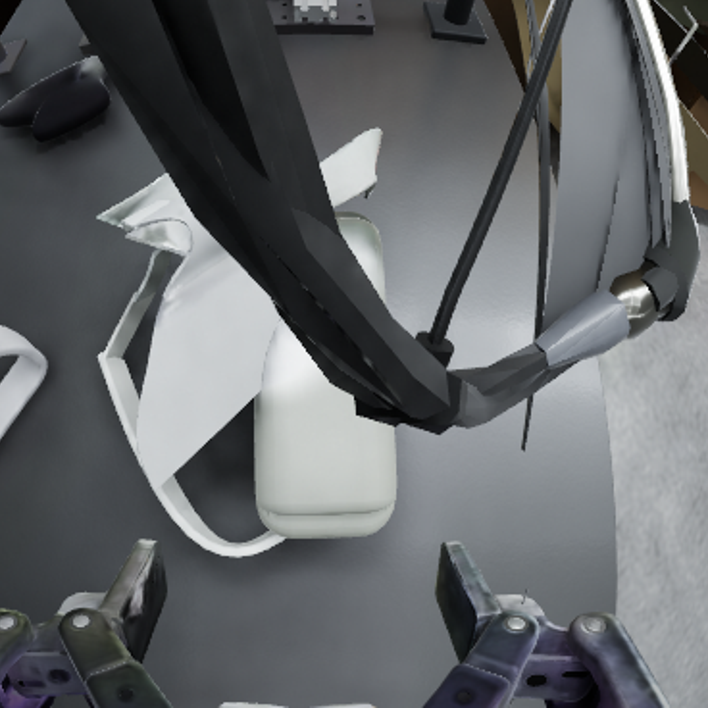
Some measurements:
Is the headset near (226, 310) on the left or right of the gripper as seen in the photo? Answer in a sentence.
To line up with the headset near (226, 310), the gripper must shift left.

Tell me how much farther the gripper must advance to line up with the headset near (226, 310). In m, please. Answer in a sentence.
The headset near (226, 310) lies ahead of the gripper tips, along the gripper axis, by 0.085 m.

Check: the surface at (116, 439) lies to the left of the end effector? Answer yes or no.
yes

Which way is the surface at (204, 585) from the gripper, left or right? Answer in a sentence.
To grasp the surface at (204, 585), the jaws have to slide left.

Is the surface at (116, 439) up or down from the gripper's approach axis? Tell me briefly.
It's down in the gripper's frame.

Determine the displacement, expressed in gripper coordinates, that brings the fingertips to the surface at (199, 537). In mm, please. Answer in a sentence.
Move the gripper 50 mm left, 41 mm down and 68 mm forward.

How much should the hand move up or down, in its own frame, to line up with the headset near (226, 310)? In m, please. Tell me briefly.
It's 0.069 m up in the gripper's frame.

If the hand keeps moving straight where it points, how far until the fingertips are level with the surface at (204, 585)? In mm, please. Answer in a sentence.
The approach-axis offset between the TCP and the surface at (204, 585) is 100 mm.

